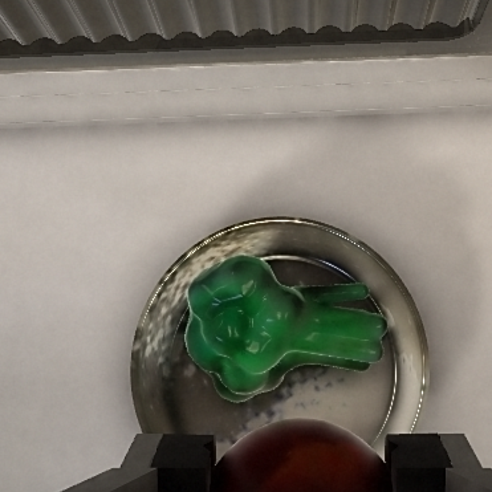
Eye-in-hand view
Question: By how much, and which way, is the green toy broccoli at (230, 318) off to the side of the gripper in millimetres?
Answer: The lateral move that lines the hand up with the green toy broccoli at (230, 318) is 20 mm to the left.

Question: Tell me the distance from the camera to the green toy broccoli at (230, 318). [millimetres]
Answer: The camera depth at the green toy broccoli at (230, 318) is 234 mm.

